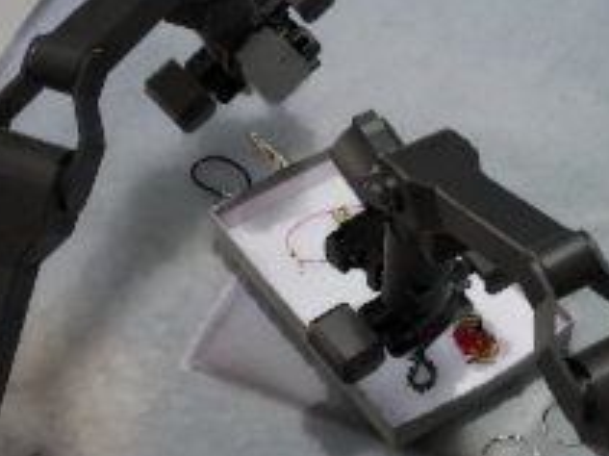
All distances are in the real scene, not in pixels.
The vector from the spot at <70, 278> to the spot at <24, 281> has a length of 0.3 m.
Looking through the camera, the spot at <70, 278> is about 1.5 m away.
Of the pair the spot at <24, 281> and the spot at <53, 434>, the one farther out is the spot at <53, 434>.
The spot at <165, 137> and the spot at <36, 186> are 0.5 m apart.
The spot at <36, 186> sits 1.2 m from the camera.
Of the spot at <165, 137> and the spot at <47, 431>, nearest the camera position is the spot at <47, 431>.
